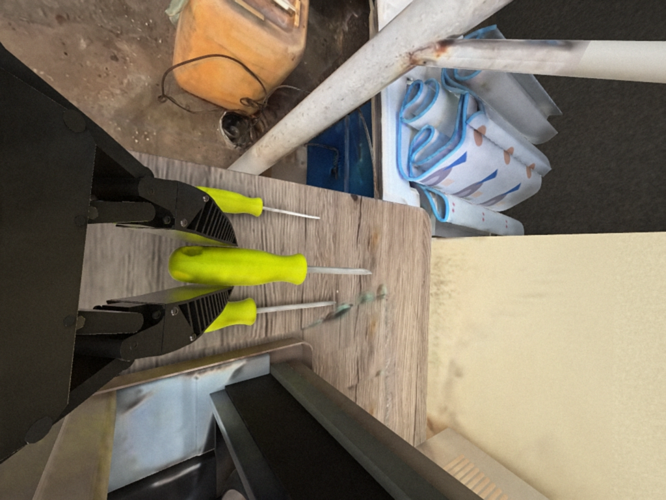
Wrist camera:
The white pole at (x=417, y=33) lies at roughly 0.349 m from the camera.
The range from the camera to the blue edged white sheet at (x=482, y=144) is 0.497 m.
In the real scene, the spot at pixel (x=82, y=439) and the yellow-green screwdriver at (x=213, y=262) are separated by 0.110 m, point to point.
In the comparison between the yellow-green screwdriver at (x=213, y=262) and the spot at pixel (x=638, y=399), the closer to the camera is the yellow-green screwdriver at (x=213, y=262).
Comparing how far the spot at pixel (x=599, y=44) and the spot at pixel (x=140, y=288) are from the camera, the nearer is the spot at pixel (x=140, y=288).
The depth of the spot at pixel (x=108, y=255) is 0.192 m.
